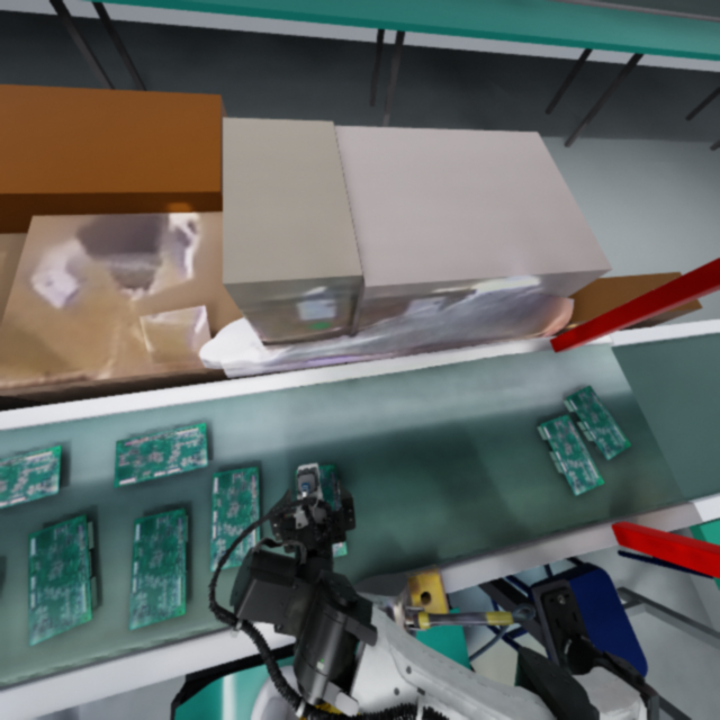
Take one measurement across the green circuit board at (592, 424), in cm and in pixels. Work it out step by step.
Actual span ≈ 8.8 cm
Endpoints: (582, 432), (609, 413)
Span in the image = √((609 - 582)² + (432 - 413)²) = 33 px
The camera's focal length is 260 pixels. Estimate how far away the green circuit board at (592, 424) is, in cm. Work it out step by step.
Depth = focal length · actual span / span in the image = 260 · 8.8 / 33 = 69.3 cm
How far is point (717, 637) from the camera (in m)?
0.902
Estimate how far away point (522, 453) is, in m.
0.613
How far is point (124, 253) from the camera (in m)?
0.690
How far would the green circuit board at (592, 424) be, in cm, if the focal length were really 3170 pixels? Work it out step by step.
Depth = focal length · actual span / span in the image = 3170 · 8.8 / 33 = 845.3 cm
